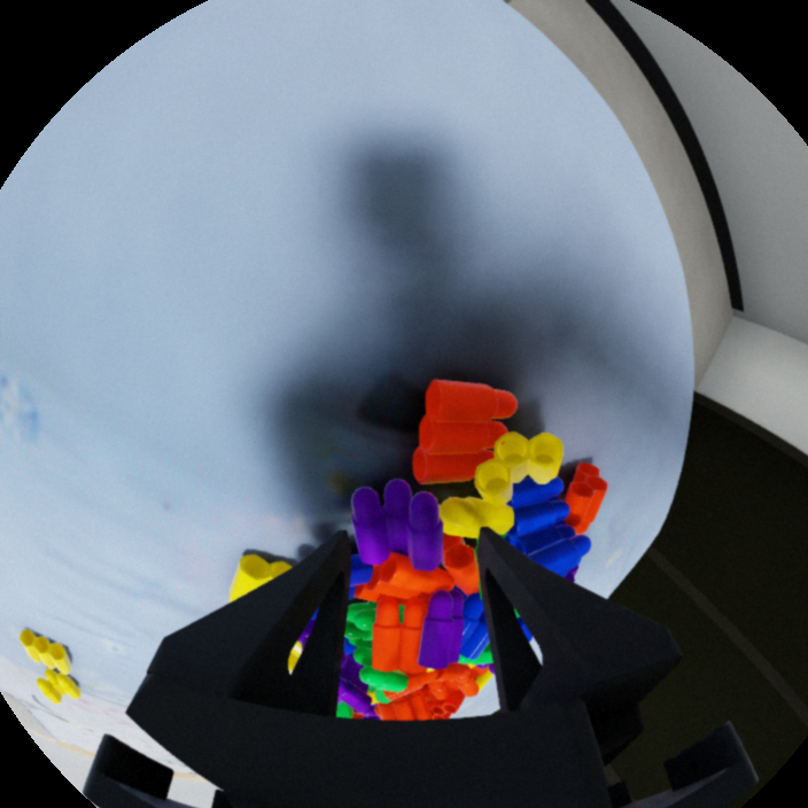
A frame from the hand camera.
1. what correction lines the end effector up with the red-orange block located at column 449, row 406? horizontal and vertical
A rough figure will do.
right by 1cm, then up by 4cm
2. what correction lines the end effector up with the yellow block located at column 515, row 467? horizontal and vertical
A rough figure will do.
right by 4cm, then up by 2cm
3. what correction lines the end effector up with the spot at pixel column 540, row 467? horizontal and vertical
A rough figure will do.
right by 5cm, then up by 2cm
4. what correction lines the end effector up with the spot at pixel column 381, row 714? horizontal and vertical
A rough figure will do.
left by 3cm, then down by 21cm
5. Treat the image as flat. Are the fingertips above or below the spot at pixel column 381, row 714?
above
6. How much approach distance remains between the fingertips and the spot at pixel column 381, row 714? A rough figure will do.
1cm
